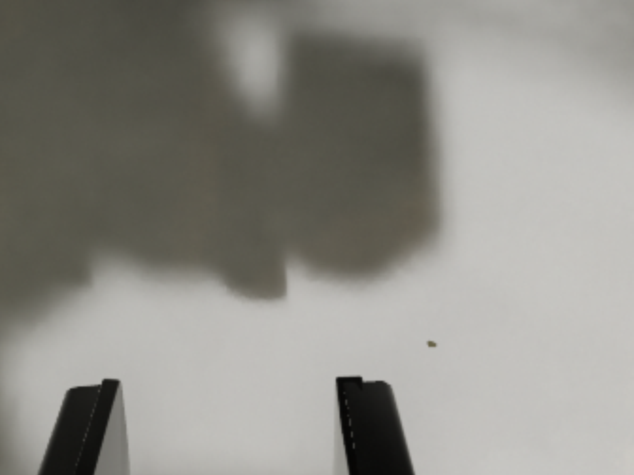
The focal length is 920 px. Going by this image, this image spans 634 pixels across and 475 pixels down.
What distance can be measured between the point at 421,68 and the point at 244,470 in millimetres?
77

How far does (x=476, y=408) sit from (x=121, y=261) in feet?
0.22

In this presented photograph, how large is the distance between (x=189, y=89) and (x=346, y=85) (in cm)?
2.8

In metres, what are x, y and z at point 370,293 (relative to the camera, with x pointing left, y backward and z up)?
(-0.009, -0.162, -0.010)

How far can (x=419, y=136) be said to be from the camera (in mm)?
160

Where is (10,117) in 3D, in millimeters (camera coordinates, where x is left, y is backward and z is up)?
(55, -162, 22)

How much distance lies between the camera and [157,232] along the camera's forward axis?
162 mm

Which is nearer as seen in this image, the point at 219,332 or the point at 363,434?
the point at 363,434

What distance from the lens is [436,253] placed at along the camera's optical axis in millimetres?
161

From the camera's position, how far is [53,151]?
0.16 metres

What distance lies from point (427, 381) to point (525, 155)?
42 millimetres

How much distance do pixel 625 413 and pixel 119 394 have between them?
92mm

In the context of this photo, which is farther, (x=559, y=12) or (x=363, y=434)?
(x=559, y=12)

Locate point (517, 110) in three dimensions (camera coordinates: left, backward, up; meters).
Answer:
(-0.034, -0.159, 0.022)

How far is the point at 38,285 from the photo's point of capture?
16.3 centimetres

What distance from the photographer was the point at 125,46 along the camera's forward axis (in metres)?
0.16

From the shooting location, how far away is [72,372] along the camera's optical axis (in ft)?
0.54

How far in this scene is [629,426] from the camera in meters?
0.16

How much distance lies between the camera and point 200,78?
16.0cm

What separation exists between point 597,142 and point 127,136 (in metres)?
0.08
